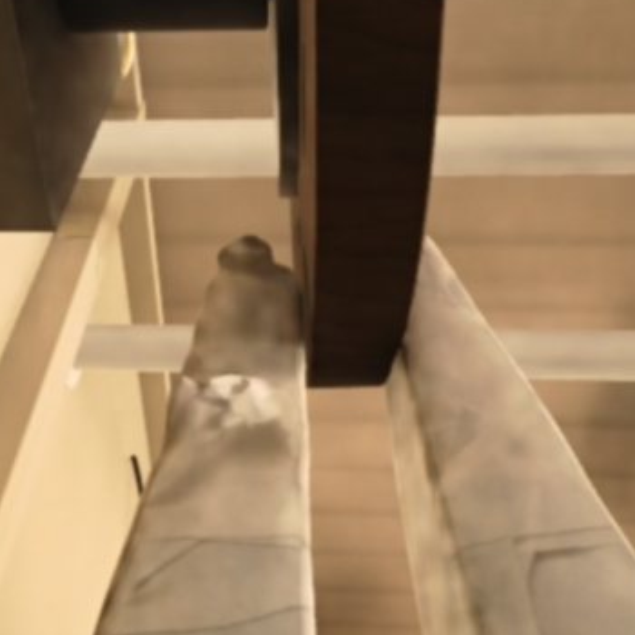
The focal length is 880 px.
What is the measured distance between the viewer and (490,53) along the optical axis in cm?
69.0

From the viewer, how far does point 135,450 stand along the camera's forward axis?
0.849 meters

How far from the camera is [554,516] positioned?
82 mm

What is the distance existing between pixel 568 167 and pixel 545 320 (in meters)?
0.358

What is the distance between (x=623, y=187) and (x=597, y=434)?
0.291 meters

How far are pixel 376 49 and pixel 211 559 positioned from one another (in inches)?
1.84

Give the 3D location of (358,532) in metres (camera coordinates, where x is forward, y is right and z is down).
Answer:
(1.039, 0.046, 0.253)

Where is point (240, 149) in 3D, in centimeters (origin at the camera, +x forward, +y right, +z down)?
(49.7, -4.4, -9.6)

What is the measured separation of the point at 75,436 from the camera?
2.019 ft

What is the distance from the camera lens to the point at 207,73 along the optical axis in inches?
27.28

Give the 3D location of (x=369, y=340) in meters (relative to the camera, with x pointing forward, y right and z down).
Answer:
(0.105, 0.006, 0.003)

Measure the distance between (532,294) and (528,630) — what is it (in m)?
0.781

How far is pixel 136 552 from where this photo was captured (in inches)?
2.99

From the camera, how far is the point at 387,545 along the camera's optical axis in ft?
3.455

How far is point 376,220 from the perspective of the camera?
3.46 inches

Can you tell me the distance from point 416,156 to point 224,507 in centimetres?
3.7

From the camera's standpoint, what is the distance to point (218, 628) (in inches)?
2.72

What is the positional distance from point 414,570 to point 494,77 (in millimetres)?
651
